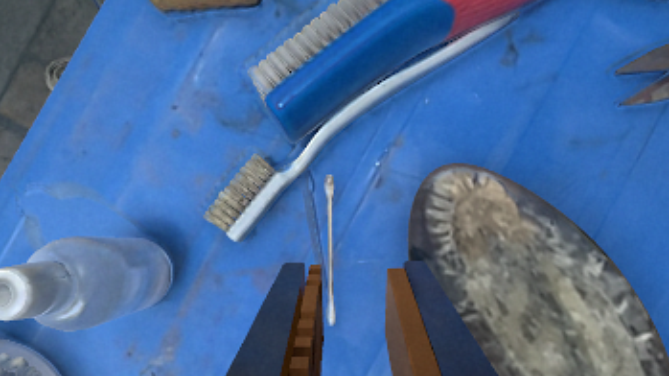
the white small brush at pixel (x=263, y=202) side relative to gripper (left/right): left
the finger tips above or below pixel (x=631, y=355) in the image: above
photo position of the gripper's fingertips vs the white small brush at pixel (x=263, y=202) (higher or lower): lower
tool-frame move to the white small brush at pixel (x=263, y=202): 4 cm left, then 1 cm down, then 11 cm forward
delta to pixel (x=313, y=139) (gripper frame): 2 cm left, then 2 cm up, then 12 cm forward
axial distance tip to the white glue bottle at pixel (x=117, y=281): 6 cm
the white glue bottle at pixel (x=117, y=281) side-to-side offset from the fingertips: 8 cm left
